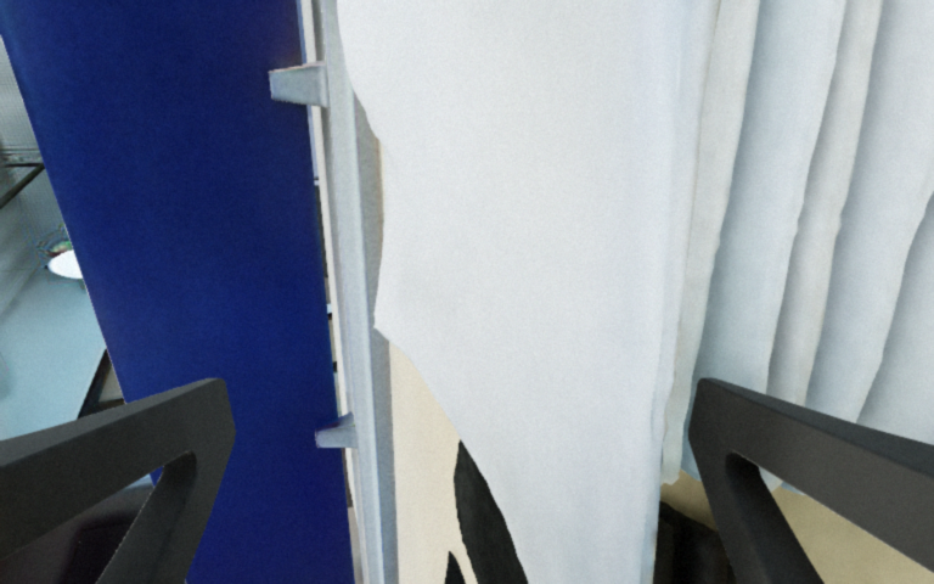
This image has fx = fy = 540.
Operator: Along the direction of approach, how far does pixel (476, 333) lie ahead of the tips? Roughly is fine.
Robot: 4 cm forward.
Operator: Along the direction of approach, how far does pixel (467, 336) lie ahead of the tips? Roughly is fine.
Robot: 4 cm forward.
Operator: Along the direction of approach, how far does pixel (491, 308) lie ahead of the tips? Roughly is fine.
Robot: 3 cm forward.
